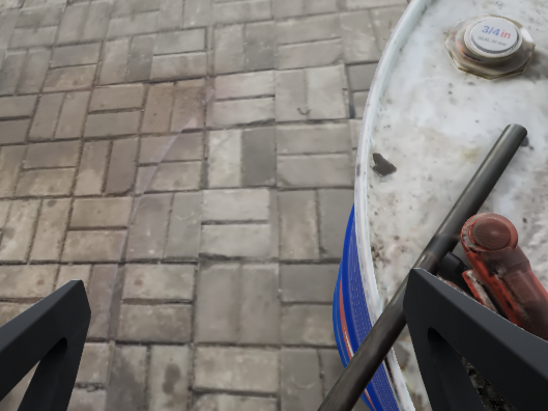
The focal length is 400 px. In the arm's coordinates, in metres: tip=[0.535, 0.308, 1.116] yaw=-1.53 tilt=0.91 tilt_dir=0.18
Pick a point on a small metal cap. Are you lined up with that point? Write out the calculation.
Small metal cap: pixel (492, 46)
Going straight down, the gripper lands at: (316, 338)
Gap right in the picture ≈ 0.143 m
Gap up in the picture ≈ 0.163 m
Picture right, in the arm's axes = (cos(yaw), sin(yaw)) = (cos(-1.53), sin(-1.53)) = (0.041, -0.999)
Picture up, in the arm's axes = (-sin(yaw), cos(yaw)) = (0.999, 0.041)
Move = gap right × picture right + gap up × picture up = 0.143 × (0.041, -0.999) + 0.163 × (0.999, 0.041) = (0.169, -0.136) m
Target = tip + move = (0.535, 0.308) + (0.169, -0.136) = (0.704, 0.172) m
Distance to move = √(0.169² + (-0.136)²) = 0.217 m
Lined up (within 0.02 m)? 0.217 ≥ 0.02, so no
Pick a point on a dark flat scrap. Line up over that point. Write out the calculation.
Dark flat scrap: pixel (381, 167)
Going straight down, the gripper lands at: (316, 338)
Gap right in the picture ≈ 0.065 m
Gap up in the picture ≈ 0.088 m
Picture right, in the arm's axes = (cos(yaw), sin(yaw)) = (cos(-1.53), sin(-1.53)) = (0.041, -0.999)
Picture up, in the arm's axes = (-sin(yaw), cos(yaw)) = (0.999, 0.041)
Move = gap right × picture right + gap up × picture up = 0.065 × (0.041, -0.999) + 0.088 × (0.999, 0.041) = (0.091, -0.061) m
Target = tip + move = (0.535, 0.308) + (0.091, -0.061) = (0.626, 0.247) m
Distance to move = √(0.091² + (-0.061)²) = 0.110 m
Already lined up (within 0.02 m)? 0.110 ≥ 0.02, so no
